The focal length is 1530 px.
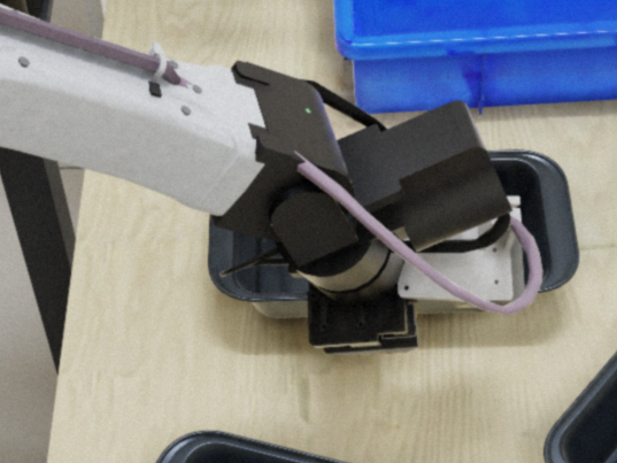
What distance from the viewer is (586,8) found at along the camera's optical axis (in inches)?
50.47

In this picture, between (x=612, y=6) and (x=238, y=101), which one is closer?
(x=238, y=101)

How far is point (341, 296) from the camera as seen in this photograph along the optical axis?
2.957 ft

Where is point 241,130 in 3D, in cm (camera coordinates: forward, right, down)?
(74.7, -3.2, -4.9)

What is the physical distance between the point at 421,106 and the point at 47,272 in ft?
1.507

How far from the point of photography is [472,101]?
1.213 metres

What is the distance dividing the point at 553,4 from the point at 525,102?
11.7cm

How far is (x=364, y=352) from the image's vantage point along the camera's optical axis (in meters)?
0.975

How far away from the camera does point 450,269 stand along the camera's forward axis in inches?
36.25

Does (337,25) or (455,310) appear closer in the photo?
(455,310)

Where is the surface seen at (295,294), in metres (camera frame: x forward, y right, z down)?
(1.040, -0.009, 0.043)

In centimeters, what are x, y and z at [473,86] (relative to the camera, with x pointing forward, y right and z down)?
(119.9, 12.9, -11.3)

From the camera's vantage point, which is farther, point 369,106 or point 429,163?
point 369,106

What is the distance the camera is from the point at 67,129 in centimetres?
71.2

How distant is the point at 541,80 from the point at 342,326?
35.4 cm

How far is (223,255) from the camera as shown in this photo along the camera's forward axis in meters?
1.063

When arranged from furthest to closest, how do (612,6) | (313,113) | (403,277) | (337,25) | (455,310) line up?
(612,6)
(337,25)
(455,310)
(403,277)
(313,113)

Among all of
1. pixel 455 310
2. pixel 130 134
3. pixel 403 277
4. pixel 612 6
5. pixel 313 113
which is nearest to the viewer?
pixel 130 134

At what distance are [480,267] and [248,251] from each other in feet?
0.769

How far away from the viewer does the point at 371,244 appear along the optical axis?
834mm

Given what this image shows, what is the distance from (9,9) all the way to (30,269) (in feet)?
2.631

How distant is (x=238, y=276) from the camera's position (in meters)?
1.065

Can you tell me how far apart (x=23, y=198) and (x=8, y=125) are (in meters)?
0.712
